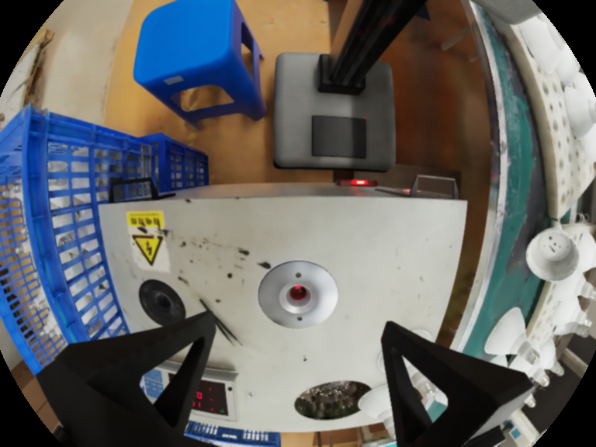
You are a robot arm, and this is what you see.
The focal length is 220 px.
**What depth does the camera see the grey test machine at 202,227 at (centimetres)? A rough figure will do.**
Roughly 30 centimeters.

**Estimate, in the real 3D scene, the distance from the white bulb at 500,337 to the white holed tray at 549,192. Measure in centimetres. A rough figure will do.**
Roughly 30 centimeters.

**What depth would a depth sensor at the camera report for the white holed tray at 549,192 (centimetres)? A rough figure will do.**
Roughly 22 centimeters.

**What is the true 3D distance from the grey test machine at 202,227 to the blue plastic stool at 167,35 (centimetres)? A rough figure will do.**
Roughly 57 centimeters.

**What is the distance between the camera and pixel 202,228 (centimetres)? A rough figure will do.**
Roughly 30 centimeters.

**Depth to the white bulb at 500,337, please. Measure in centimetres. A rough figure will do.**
Roughly 27 centimeters.

